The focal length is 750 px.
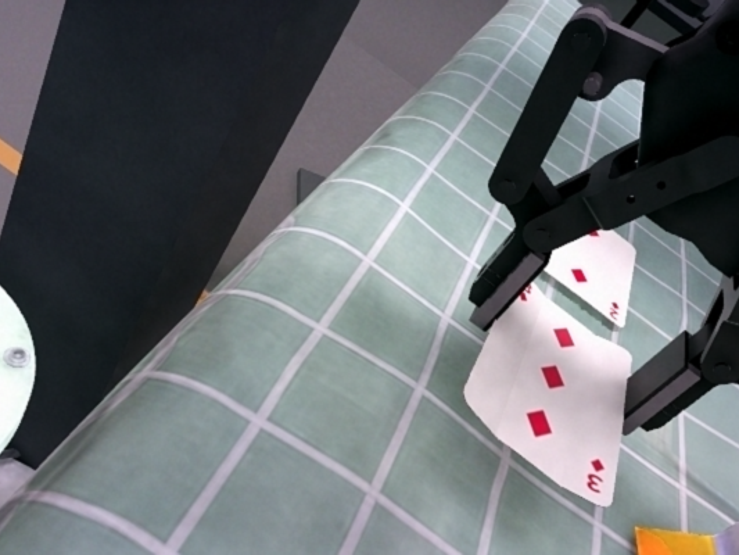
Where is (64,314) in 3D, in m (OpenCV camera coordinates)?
(-0.266, 0.032, 0.656)

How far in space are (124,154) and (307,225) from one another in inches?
12.00

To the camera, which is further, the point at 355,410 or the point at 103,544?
the point at 355,410

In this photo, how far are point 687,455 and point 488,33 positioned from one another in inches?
14.60

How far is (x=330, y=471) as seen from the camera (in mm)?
211

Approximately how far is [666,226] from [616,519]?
0.351 feet

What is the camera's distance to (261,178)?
67.3 cm

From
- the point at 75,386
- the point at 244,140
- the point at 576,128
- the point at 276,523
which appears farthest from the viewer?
the point at 75,386

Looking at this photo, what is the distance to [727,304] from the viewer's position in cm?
22.5

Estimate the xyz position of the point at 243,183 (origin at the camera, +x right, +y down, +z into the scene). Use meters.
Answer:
(-0.106, -0.079, 0.630)

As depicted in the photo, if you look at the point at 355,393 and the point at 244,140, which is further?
the point at 244,140

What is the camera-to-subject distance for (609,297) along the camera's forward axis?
1.176ft

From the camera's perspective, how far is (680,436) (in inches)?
12.54

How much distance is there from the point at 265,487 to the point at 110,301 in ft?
1.538

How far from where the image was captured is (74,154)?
0.566m

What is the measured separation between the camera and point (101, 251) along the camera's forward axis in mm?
603

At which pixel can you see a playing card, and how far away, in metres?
[573, 436], 0.238 metres

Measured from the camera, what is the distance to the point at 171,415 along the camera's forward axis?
0.666ft
